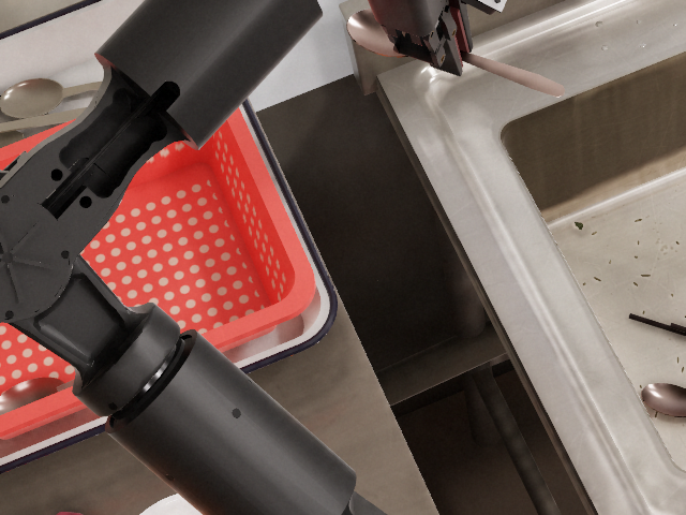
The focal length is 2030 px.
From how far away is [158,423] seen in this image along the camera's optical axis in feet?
3.51

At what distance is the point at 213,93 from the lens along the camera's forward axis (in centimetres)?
100.2

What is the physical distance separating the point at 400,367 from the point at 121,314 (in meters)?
1.28

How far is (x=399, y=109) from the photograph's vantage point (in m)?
1.92

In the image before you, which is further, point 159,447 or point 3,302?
point 159,447

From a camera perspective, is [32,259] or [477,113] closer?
[32,259]

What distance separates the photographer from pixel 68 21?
161.3 cm

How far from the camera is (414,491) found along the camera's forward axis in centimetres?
141.1

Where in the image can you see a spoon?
[558,91]

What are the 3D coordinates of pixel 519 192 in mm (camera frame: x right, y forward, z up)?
(162, 1866, 60)

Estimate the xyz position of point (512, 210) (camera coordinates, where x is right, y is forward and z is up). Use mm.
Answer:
(155, 1857, 43)

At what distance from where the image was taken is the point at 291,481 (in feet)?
3.57

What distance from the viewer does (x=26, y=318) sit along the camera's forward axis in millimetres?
1005

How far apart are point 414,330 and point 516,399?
0.753ft

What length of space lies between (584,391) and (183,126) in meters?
0.83

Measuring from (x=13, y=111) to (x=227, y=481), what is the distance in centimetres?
61.7

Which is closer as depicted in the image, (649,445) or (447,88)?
(649,445)

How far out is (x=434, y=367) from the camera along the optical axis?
2337 millimetres
